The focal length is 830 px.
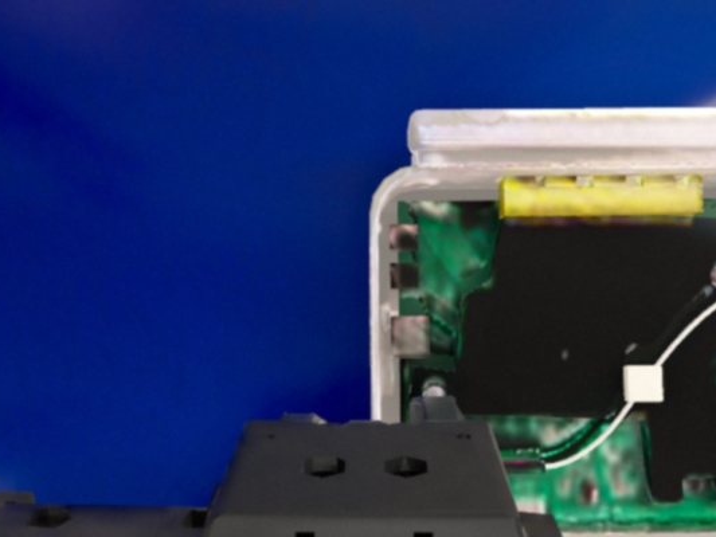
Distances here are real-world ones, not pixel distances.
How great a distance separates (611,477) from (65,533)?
171mm

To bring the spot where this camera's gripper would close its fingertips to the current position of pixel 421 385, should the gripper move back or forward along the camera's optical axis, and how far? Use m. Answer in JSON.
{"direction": "forward", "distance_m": 0.037}

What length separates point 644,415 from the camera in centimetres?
23.3

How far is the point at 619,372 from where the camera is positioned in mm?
234

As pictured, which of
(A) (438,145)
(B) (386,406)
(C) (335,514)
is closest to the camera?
(C) (335,514)

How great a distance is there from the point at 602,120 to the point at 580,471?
0.325 feet

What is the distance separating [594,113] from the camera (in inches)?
8.67

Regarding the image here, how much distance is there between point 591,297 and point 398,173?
0.066 meters

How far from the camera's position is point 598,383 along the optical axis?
234 mm

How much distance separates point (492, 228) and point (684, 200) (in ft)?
0.178

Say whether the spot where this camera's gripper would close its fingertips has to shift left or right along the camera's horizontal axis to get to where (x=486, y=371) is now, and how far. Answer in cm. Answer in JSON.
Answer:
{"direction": "right", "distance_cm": 3.4}

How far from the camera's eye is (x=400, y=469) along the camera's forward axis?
104 mm

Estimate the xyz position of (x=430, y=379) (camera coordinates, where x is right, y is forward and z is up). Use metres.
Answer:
(0.021, 0.235, -0.031)

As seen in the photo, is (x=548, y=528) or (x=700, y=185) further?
(x=700, y=185)

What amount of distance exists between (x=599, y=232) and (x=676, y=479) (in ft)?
0.238

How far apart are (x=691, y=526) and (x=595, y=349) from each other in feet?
0.188

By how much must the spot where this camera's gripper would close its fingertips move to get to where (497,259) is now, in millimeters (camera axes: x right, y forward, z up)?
(37, 40, 37)

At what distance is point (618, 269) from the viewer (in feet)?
0.776

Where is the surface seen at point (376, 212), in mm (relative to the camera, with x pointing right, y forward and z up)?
(5, 227, 15)

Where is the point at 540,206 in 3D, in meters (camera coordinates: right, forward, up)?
(0.052, 0.234, 0.018)

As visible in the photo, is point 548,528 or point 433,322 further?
point 433,322

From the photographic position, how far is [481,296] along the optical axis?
0.776ft

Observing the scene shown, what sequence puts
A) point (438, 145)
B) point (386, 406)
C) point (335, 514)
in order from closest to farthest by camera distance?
point (335, 514) < point (438, 145) < point (386, 406)

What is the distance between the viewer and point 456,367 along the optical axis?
23.5 cm

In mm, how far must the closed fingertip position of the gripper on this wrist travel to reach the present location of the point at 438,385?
42

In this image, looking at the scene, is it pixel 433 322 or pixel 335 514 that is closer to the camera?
pixel 335 514

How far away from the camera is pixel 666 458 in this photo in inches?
9.11
